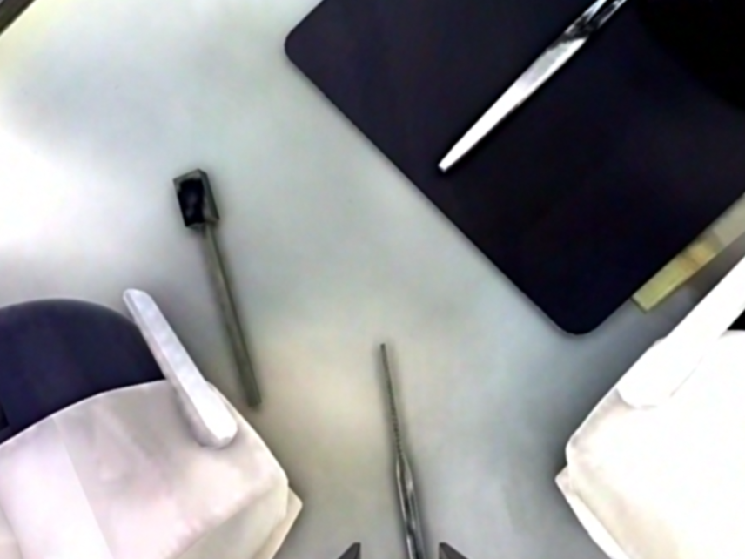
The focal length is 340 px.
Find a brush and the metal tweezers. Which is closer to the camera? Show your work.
Brush: pixel (188, 193), depth ≈ 23.9 cm
Metal tweezers: pixel (538, 77), depth ≈ 21.2 cm
Compare the depths: 21.2 < 23.9
Answer: metal tweezers
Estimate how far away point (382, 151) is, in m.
0.23
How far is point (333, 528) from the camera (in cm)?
21.4
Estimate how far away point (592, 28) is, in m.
0.21
